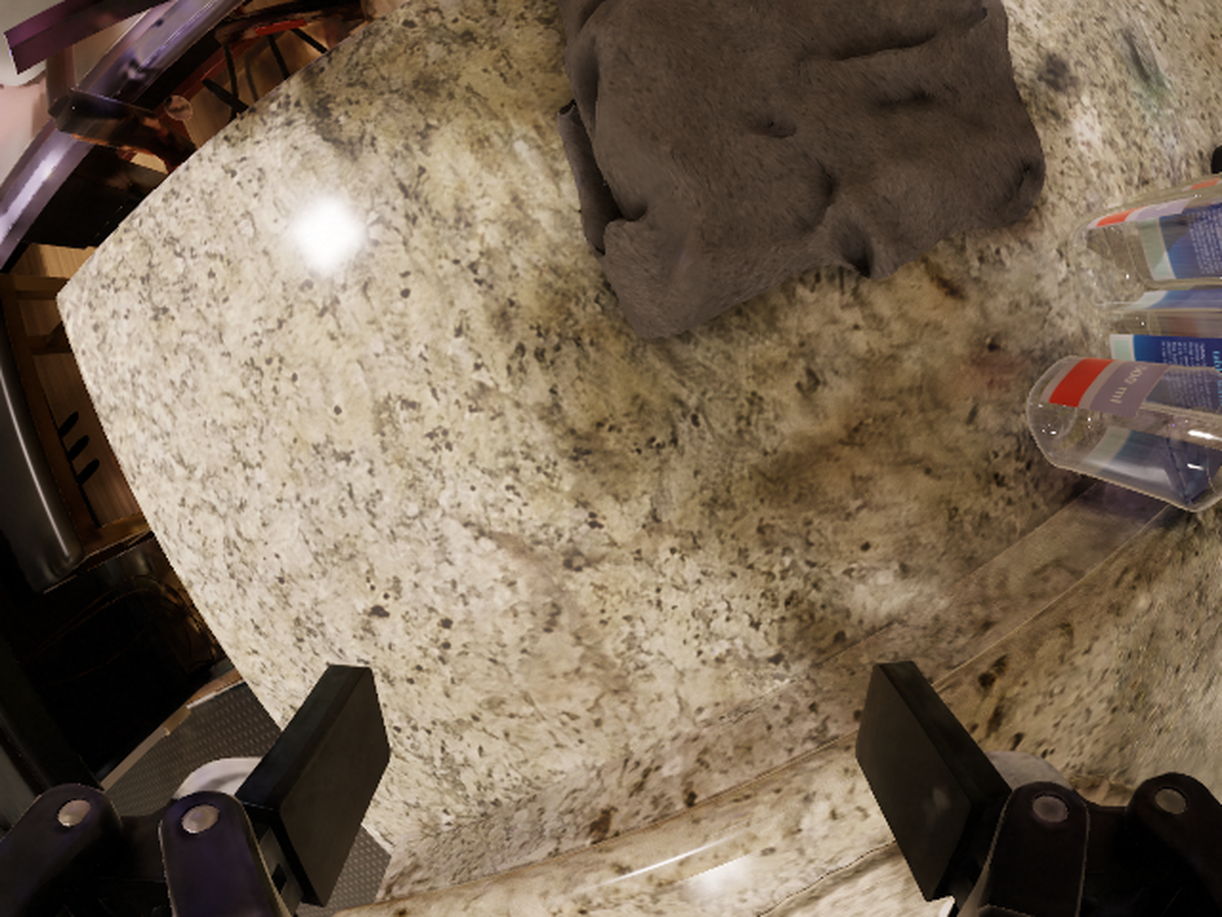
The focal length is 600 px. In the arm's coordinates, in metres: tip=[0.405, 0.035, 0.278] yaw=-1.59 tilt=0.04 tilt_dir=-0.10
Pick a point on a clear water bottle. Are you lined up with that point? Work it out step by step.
Clear water bottle: at (1154, 411)
Spot straight below the gripper: (613, 465)
Error right in the picture ≈ 0.251 m
Error up in the picture ≈ 0.045 m
Picture right, in the arm's axes = (cos(yaw), sin(yaw)) = (cos(-1.59), sin(-1.59)) = (-0.019, -1.000)
Picture up, in the arm's axes = (-sin(yaw), cos(yaw)) = (1.000, -0.019)
Move = error right * picture right + error up * picture up = 0.251 * (-0.019, -1.000) + 0.045 * (1.000, -0.019) = (0.040, -0.252) m
New position = tip + move = (0.405, 0.035) + (0.040, -0.252) = (0.445, -0.217) m
Length of the move = sqrt(0.040^2 + (-0.252)^2) = 0.255 m
Lined up (within 0.02 m)? 0.255 >= 0.02, so no
